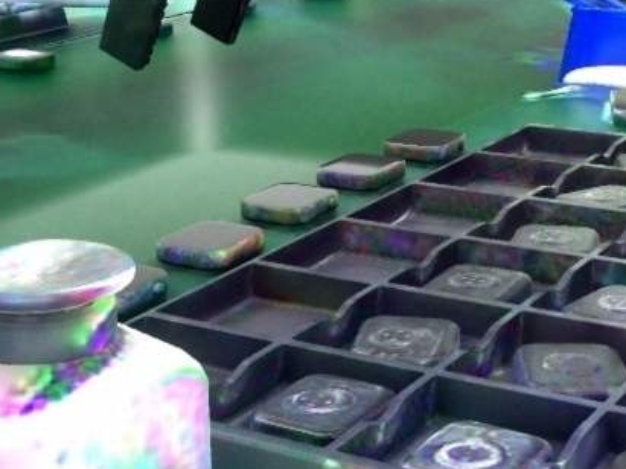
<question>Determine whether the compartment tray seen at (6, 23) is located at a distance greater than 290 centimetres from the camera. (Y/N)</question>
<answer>N</answer>
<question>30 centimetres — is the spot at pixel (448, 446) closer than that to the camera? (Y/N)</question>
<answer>N</answer>
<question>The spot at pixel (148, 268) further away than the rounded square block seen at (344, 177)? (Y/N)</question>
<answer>N</answer>
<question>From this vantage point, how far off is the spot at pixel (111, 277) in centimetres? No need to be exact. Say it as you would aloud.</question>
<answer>thirty-six centimetres</answer>
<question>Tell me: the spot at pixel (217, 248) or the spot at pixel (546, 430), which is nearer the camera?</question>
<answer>the spot at pixel (546, 430)</answer>
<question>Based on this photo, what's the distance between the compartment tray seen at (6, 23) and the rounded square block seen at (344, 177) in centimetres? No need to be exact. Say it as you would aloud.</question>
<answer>sixty-two centimetres</answer>
